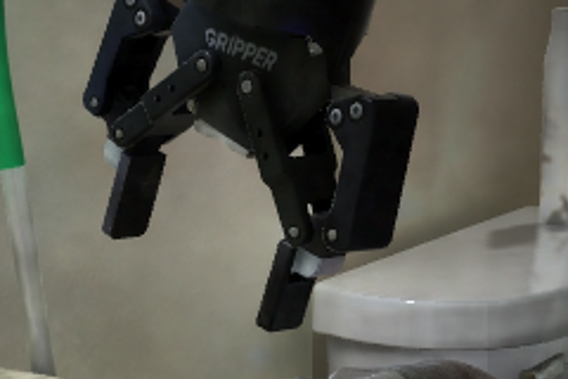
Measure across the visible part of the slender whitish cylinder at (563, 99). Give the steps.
Actual size: about 21.1 cm
Edge pixels: (559, 224), (567, 7)
Size in the image = sqrt((567 - 559)^2 + (224 - 7)^2) = 217 px
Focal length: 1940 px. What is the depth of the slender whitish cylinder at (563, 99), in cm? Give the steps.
Depth = focal length * actual size / size in the image = 1940 * 21.1 / 217 = 188.6 cm
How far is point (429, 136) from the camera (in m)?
1.93
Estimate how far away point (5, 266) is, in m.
1.39
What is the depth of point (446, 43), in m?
1.93
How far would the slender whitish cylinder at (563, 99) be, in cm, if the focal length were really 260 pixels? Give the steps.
Depth = focal length * actual size / size in the image = 260 * 21.1 / 217 = 25.3 cm
